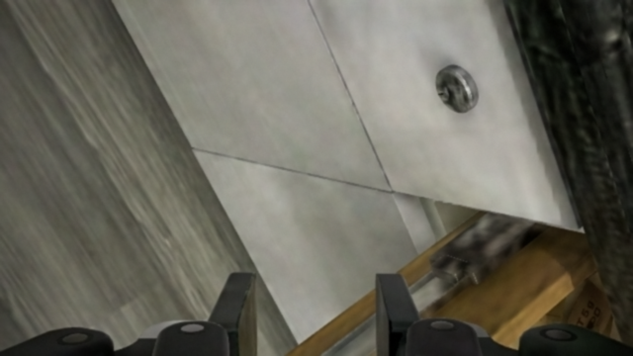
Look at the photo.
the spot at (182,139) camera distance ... 102 cm
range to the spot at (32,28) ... 90 cm
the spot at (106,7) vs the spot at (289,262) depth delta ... 16 cm
